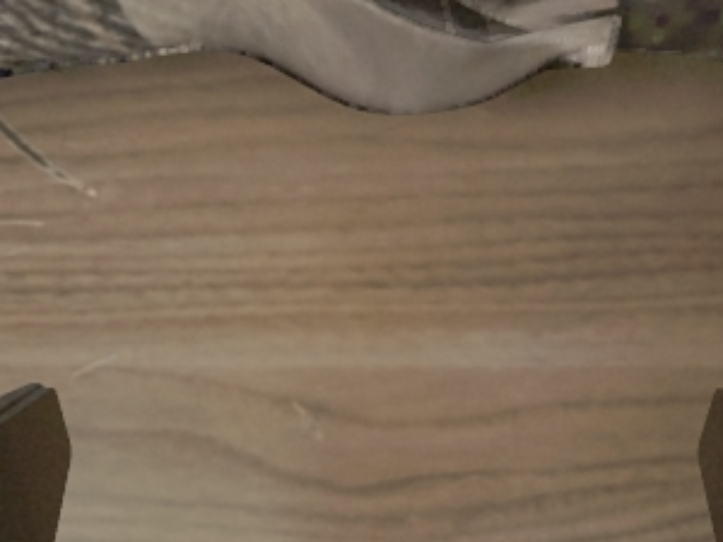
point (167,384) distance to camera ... 365 millimeters
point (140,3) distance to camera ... 337 millimeters
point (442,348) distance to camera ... 364 millimeters
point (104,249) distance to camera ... 367 millimeters
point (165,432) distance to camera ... 365 millimeters
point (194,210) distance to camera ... 367 millimeters
